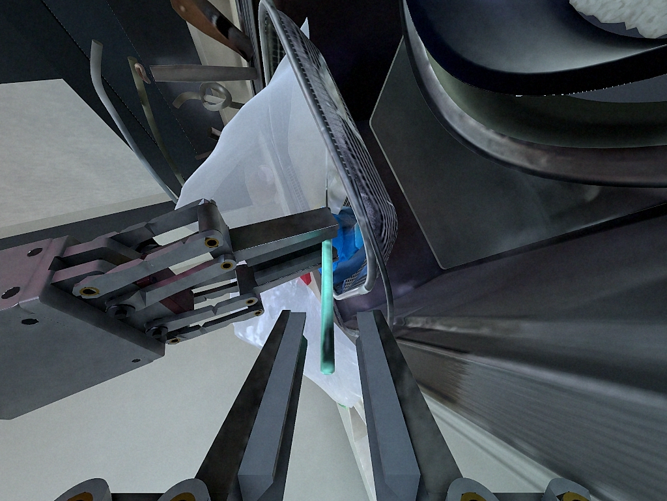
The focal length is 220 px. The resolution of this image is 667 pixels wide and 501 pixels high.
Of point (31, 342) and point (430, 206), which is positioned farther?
point (430, 206)

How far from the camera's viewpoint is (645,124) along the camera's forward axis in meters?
0.13

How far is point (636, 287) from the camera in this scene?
0.08 m

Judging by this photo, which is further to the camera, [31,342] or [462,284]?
[462,284]

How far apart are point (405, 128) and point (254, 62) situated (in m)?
0.25

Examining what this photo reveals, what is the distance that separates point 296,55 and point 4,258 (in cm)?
21.5

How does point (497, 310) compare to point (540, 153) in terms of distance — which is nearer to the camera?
point (497, 310)

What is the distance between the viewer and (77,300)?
0.322ft

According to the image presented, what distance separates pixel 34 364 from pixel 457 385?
0.647ft

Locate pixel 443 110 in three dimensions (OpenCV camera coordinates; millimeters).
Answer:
(98, -124, 192)

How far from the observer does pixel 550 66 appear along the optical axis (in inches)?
4.08

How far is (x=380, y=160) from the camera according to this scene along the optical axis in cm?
42.3

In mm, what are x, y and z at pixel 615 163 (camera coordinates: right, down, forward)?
(147, -45, 112)

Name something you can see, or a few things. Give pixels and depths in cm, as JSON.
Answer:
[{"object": "mint green handled utensil", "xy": [330, 369], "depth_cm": 9.9}, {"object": "steel wire basket", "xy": [342, 150], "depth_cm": 15.9}, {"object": "curved grey strip", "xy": [177, 102], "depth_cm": 36.8}, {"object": "flat grey bar", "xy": [204, 74], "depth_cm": 27.5}, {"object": "brown knife handle", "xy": [200, 15], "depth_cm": 24.5}]

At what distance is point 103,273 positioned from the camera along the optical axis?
9.6 centimetres

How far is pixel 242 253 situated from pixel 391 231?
110mm

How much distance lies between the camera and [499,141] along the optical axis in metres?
0.16

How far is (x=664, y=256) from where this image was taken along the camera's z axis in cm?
10.1
